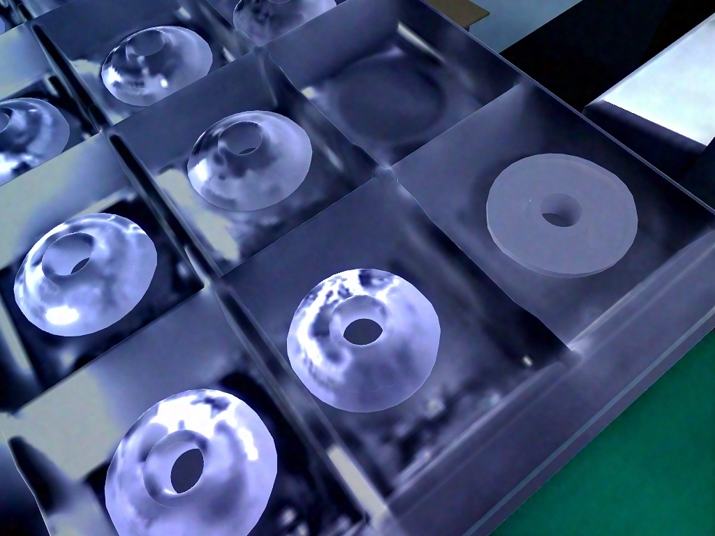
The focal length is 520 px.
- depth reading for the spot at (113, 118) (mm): 180
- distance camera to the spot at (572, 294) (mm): 138
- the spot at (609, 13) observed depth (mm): 996
